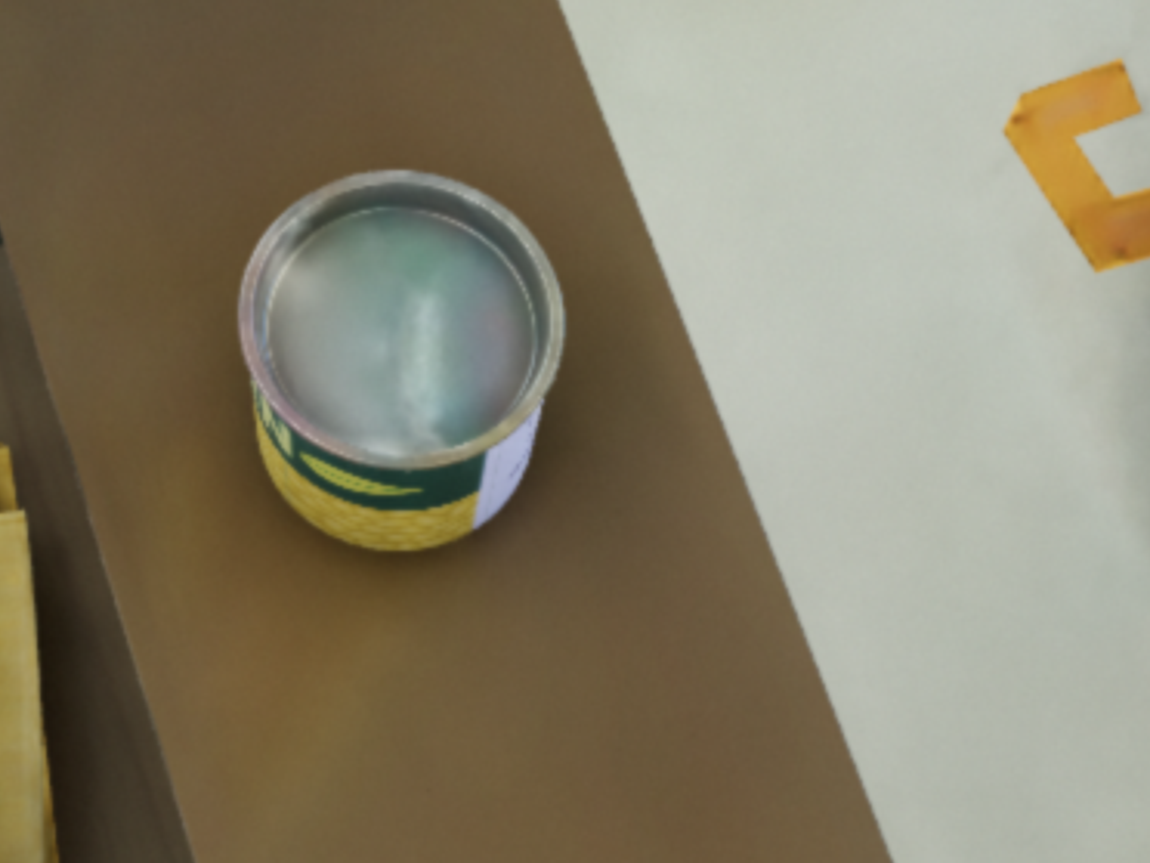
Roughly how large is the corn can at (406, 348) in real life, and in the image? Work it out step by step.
Actual span ≈ 8.2 cm
Edges: (373, 173), (443, 543)
Span in the image = sqrt((443 - 373)^2 + (543 - 173)^2) = 377 px
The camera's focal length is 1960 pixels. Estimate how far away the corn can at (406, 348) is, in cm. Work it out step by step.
Depth = focal length * actual span / span in the image = 1960 * 8.2 / 377 = 42.6 cm
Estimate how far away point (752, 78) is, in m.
1.44
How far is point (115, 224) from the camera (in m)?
0.46
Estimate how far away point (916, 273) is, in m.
1.42
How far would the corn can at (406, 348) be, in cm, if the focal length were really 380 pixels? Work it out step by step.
Depth = focal length * actual span / span in the image = 380 * 8.2 / 377 = 8.3 cm
